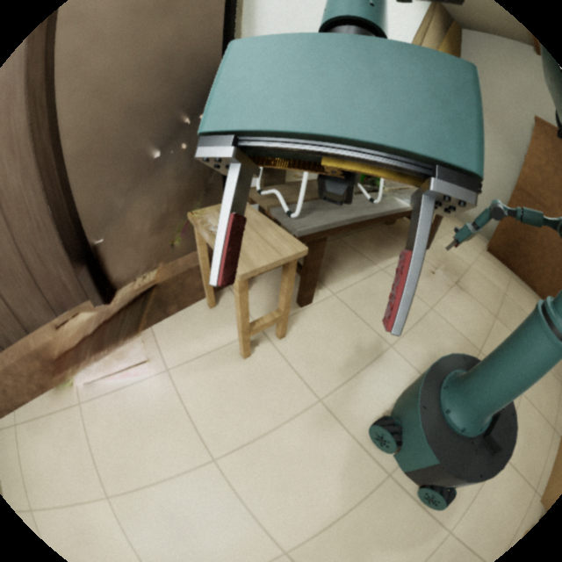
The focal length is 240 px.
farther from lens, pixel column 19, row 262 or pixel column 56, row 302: pixel column 56, row 302
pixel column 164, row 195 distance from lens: 0.776 m
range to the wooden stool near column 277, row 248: 0.702 m
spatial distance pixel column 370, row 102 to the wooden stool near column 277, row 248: 0.620 m
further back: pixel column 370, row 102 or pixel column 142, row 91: pixel column 142, row 91
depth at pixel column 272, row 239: 0.739 m
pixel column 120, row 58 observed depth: 0.385 m
